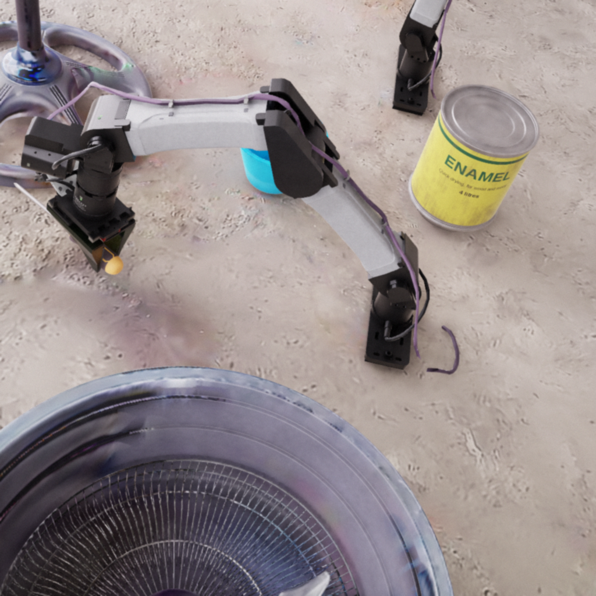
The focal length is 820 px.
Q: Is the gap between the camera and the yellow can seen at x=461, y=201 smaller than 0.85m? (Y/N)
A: N
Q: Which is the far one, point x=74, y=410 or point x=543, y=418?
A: point x=543, y=418
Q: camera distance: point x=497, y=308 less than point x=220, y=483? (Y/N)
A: N
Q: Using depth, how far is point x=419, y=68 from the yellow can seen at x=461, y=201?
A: 0.39m
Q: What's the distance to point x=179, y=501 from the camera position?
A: 1.09m
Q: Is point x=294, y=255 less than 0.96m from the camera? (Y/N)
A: N
